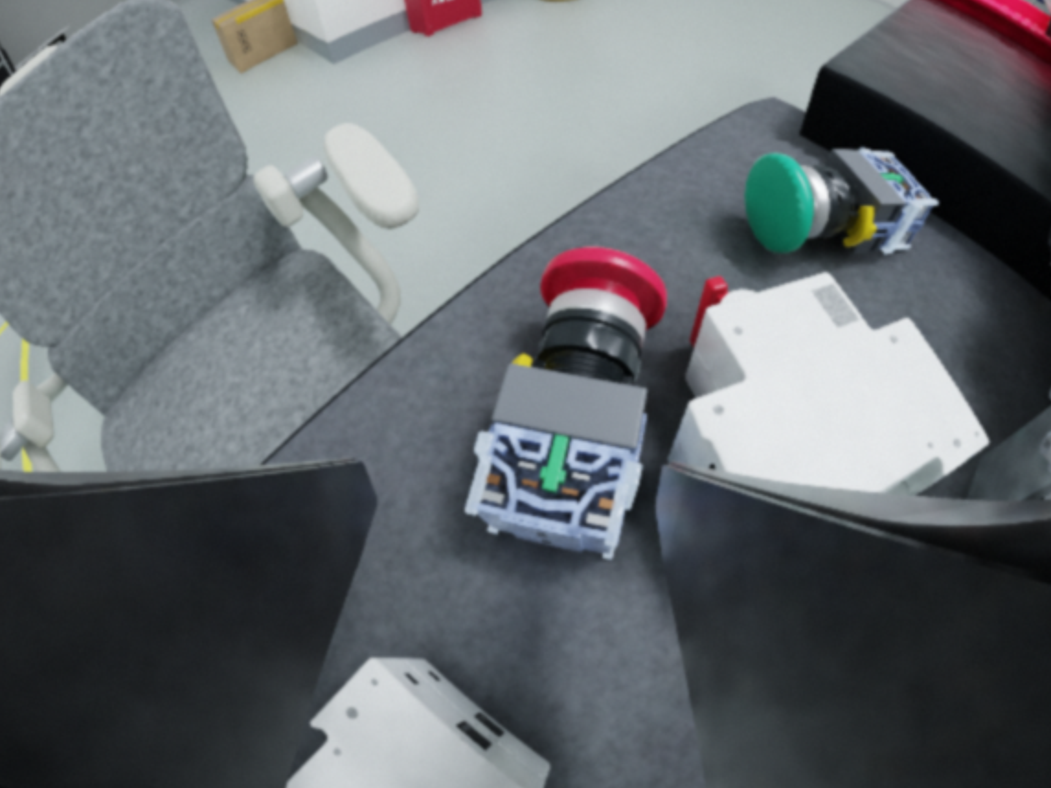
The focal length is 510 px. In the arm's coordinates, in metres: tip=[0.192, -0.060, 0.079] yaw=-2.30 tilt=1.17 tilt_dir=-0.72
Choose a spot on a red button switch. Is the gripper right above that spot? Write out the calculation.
Red button switch: pixel (566, 412)
Going straight down, the gripper lands at: (526, 521)
Offset right in the picture ≈ 0.009 m
Offset up in the picture ≈ 0.026 m
Picture right, in the arm's axes = (cos(yaw), sin(yaw)) = (cos(-2.30), sin(-2.30)) = (-0.666, -0.746)
Picture up, in the arm's axes = (-sin(yaw), cos(yaw)) = (0.746, -0.666)
Move = offset right × picture right + offset up × picture up = 0.009 × (-0.666, -0.746) + 0.026 × (0.746, -0.666) = (0.013, -0.024) m
Target = tip + move = (0.192, -0.060) + (0.013, -0.024) = (0.205, -0.084) m
Distance to move = √(0.013² + (-0.024)²) = 0.027 m
Lined up (within 0.02 m)? 0.027 ≥ 0.02, so no
